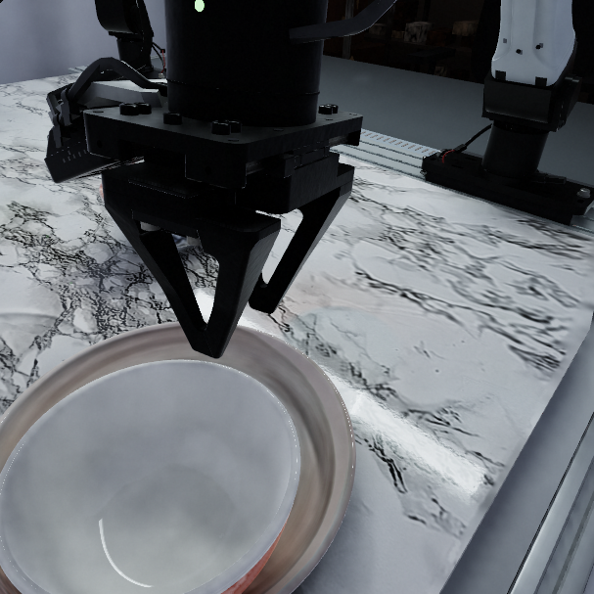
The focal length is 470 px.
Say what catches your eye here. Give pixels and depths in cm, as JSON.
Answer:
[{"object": "bowl", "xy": [120, 460], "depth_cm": 23.7}]

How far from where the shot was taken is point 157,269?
0.623 feet

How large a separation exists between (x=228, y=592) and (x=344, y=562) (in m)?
0.087

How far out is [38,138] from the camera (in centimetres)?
69.4

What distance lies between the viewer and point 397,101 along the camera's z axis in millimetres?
922

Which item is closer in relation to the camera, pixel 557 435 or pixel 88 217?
pixel 557 435

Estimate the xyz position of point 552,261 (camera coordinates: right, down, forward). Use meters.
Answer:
(0.246, -0.034, 0.453)

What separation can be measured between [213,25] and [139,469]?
202 millimetres

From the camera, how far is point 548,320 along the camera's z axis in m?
0.380

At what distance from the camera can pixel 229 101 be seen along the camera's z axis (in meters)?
0.155

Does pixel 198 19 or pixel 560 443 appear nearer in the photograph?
pixel 198 19

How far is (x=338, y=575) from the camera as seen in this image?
22.3cm

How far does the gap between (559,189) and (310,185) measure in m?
0.477

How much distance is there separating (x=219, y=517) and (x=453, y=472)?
133 millimetres

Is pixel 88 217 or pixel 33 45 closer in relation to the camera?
pixel 88 217

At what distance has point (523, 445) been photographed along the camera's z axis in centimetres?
28.3

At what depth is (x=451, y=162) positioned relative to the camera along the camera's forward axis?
60.0 cm

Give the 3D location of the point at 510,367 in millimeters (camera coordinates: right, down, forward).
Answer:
(152, 50, 336)
